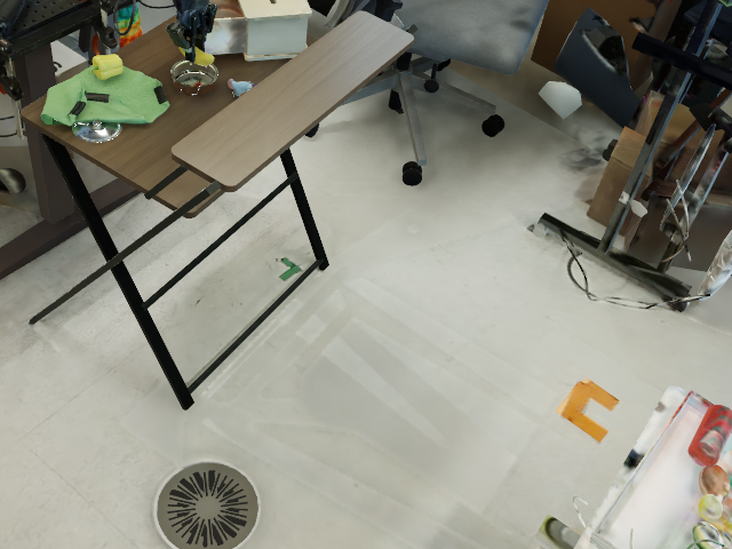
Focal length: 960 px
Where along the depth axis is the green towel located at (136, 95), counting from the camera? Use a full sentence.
Along the camera's viewing axis, the green towel located at (136, 95) is 200 cm out.
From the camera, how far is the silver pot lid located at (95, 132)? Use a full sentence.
The depth of the silver pot lid located at (95, 132) is 190 cm.
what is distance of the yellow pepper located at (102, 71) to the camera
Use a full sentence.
From the viewpoint of this photo, the yellow pepper located at (102, 71) is 199 cm away.
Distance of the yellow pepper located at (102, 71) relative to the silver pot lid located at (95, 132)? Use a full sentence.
The silver pot lid located at (95, 132) and the yellow pepper located at (102, 71) are 16 cm apart.
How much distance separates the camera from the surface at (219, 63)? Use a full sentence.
From where the picture was taken, the surface at (219, 63) is about 211 cm away.
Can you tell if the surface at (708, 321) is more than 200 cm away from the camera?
Yep
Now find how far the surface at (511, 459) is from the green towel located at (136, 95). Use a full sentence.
Measured point to point, the green towel located at (136, 95) and the surface at (511, 459) are 123 cm apart.
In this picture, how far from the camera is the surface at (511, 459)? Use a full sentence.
The range from the camera to the surface at (511, 459) is 235 cm.
